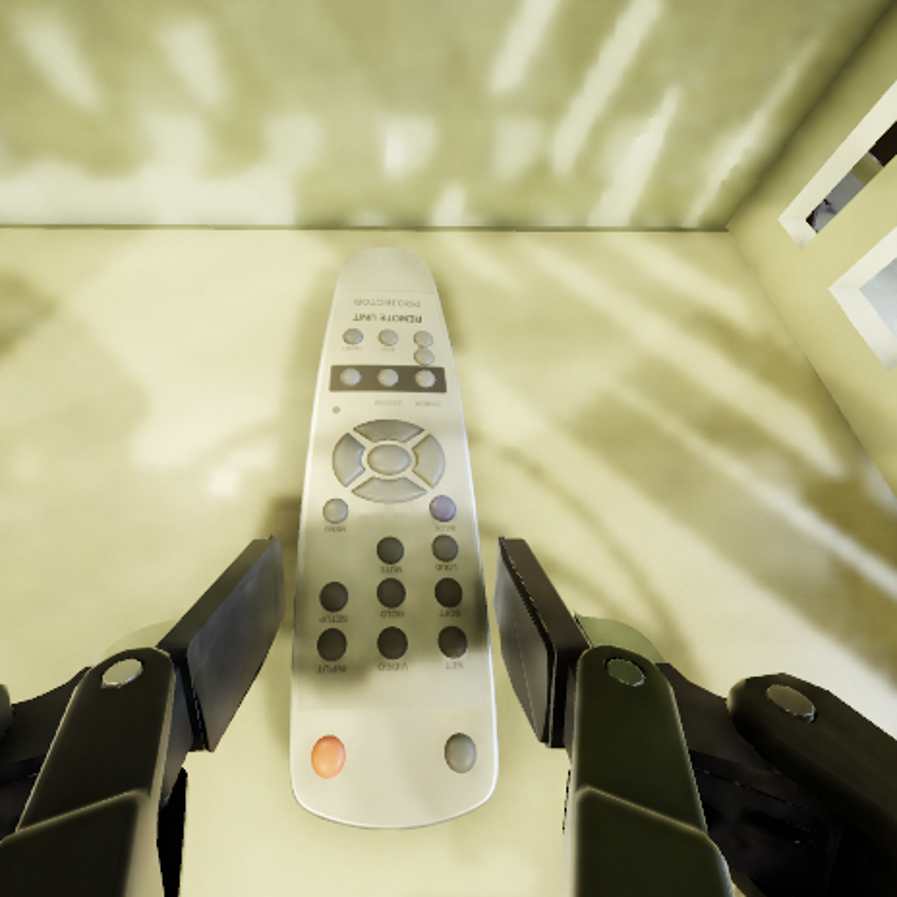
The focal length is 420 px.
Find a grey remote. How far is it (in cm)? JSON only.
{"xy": [397, 664], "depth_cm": 9.6}
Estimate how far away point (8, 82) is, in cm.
14.7
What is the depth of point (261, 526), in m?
0.127
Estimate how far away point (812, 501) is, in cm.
13.5
